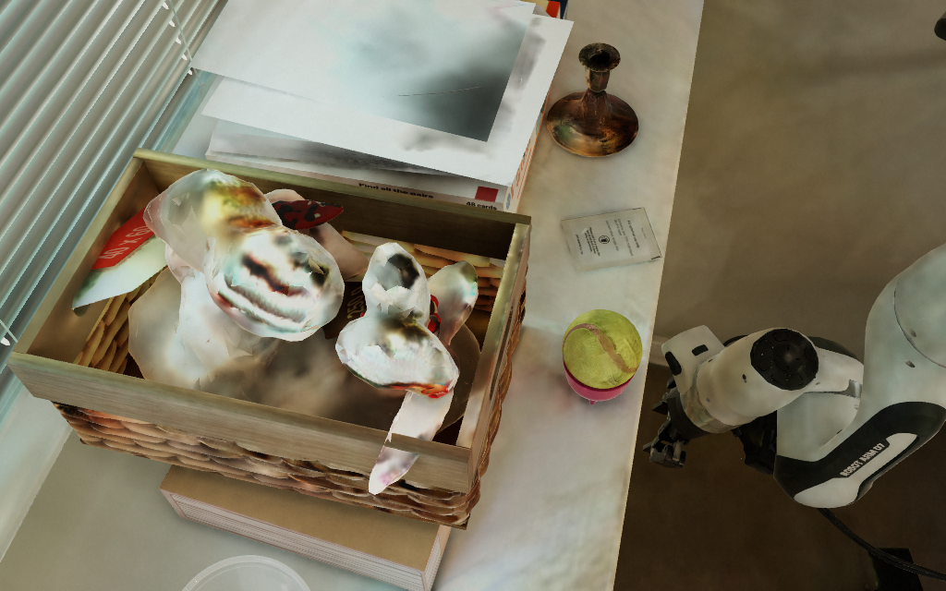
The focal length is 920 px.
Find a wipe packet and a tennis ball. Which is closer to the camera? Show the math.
Wipe packet: at (605, 233), depth: about 86.6 cm
Tennis ball: at (601, 340), depth: about 70.6 cm
Depths: 70.6 < 86.6
Answer: tennis ball
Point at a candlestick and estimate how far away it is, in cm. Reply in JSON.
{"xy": [612, 127], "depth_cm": 93.3}
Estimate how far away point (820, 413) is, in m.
1.001
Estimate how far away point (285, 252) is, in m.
0.538
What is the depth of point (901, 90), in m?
1.333
